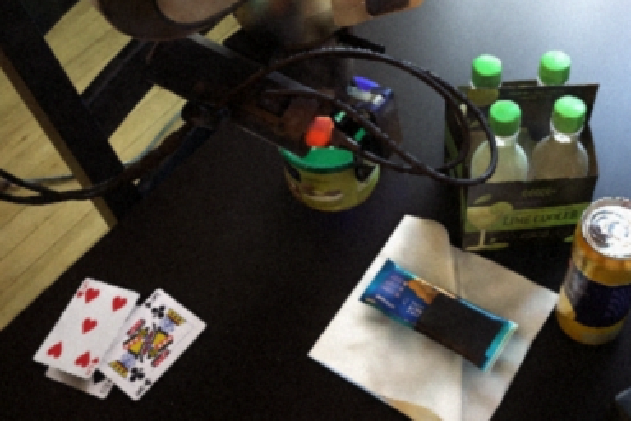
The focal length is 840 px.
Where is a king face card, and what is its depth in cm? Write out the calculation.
Position in the image: (142, 359)
Edge pixels: (113, 381), (182, 306)
Span in pixels = sqrt((182 - 113)^2 + (381 - 306)^2) = 102 px
Physical span: about 8.7 cm
Depth = focal length * physical span / span in pixels = 840 * 8.7 / 102 = 71.6 cm
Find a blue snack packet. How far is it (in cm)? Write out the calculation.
Position in the image: (482, 337)
Edge pixels: (374, 276), (502, 349)
Span in pixels = sqrt((502 - 374)^2 + (349 - 276)^2) = 147 px
Physical span: about 13.0 cm
Depth = focal length * physical span / span in pixels = 840 * 13.0 / 147 = 74.3 cm
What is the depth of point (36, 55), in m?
0.72
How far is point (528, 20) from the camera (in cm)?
96.3
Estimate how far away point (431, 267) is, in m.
0.76
